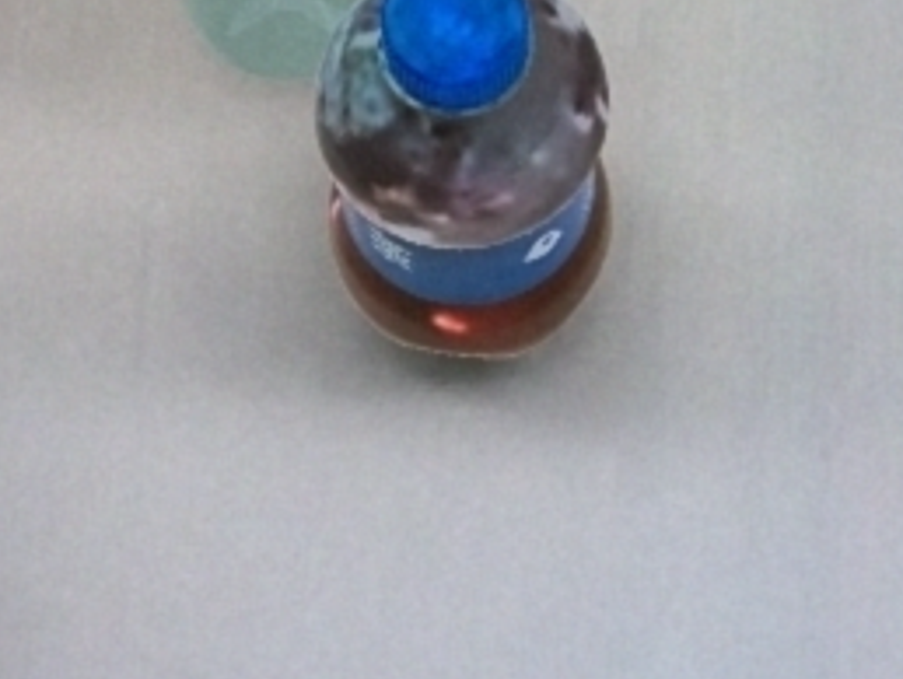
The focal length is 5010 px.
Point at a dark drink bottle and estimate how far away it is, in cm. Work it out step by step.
Position in the image: (407, 225)
Opposite edges: (326, 163), (601, 154)
Span in the image = sqrt((601 - 326)**2 + (163 - 154)**2) = 275 px
True span ~ 5.8 cm
Depth = focal length * true span / span in the image = 5010 * 5.8 / 275 = 105.7 cm
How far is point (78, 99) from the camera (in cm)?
118.4
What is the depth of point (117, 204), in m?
1.174
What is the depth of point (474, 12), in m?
1.014
